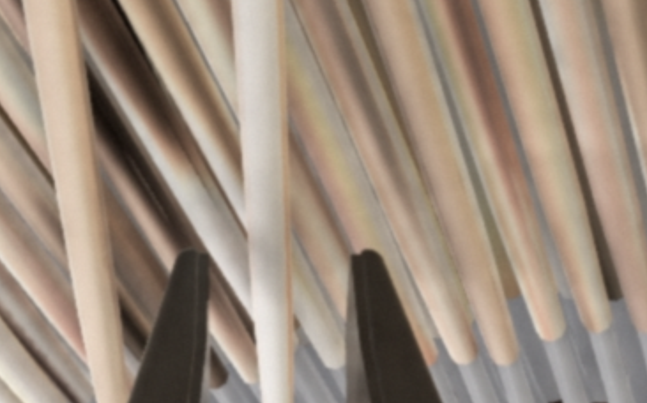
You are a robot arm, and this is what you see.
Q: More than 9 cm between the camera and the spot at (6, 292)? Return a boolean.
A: true
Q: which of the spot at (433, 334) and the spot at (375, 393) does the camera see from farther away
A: the spot at (433, 334)
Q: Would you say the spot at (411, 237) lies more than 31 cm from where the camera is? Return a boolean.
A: false
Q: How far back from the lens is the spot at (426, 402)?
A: 13.8 cm
